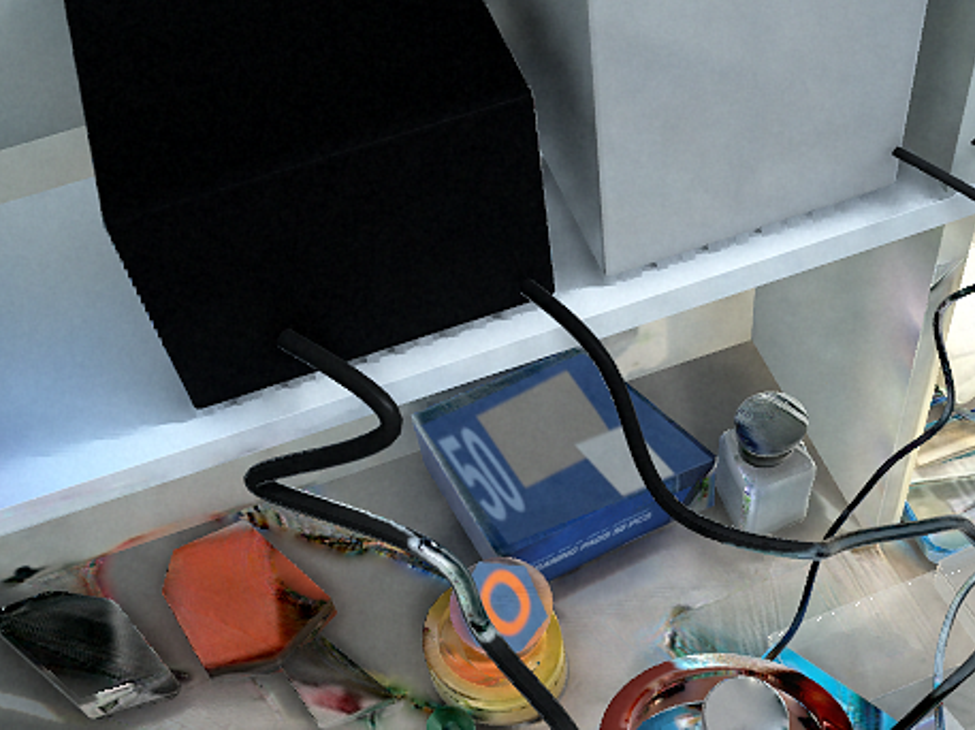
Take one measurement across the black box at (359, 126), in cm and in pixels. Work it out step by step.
True size ≈ 14.9 cm
Endpoints: (98, 201), (526, 79)
Size in the image = √((526 - 98)² + (201 - 79)²) = 445 px
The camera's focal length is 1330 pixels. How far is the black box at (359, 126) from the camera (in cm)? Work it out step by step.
Distance from the camera = focal length × true size / size in the image = 1330 × 14.9 / 445 = 44.5 cm
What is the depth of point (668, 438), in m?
0.774
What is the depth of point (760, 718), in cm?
44.9
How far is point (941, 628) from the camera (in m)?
0.695
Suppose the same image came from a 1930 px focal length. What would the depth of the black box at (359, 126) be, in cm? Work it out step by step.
Distance from the camera = focal length × true size / size in the image = 1930 × 14.9 / 445 = 64.6 cm
